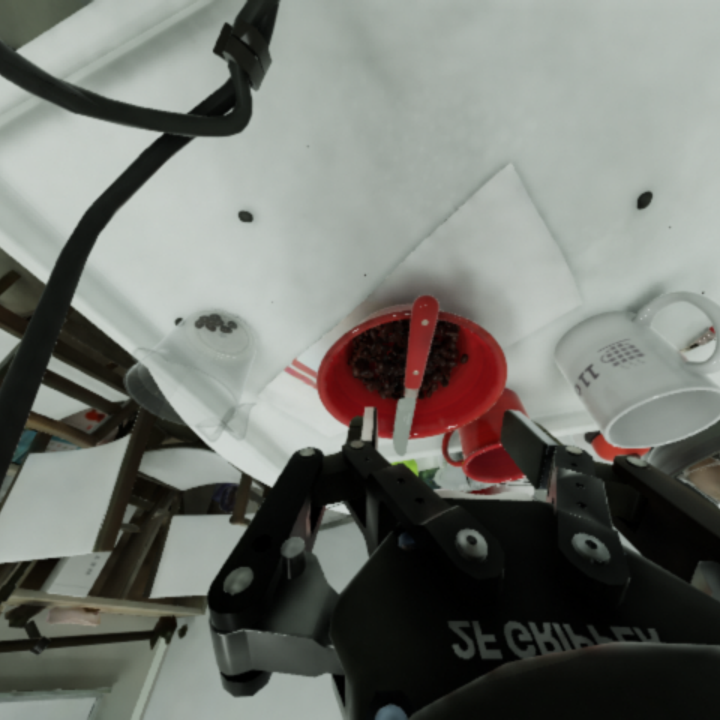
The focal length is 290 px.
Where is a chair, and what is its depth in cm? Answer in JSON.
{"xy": [92, 509], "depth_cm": 82.0}
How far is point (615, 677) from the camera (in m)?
0.03
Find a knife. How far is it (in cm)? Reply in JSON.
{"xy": [414, 378], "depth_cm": 23.0}
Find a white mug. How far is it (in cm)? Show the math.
Pixel: (659, 399)
Endpoints: (637, 313), (675, 440)
Size in the image = √((675 − 637)² + (440 − 313)²) = 133 px
Real size ≈ 11.1 cm
Depth = focal length × real size / size in the image = 290 × 11.1 / 133 = 24.2 cm
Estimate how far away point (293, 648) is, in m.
0.06
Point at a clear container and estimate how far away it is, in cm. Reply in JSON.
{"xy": [212, 383], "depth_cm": 28.6}
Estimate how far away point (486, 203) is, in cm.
20.1
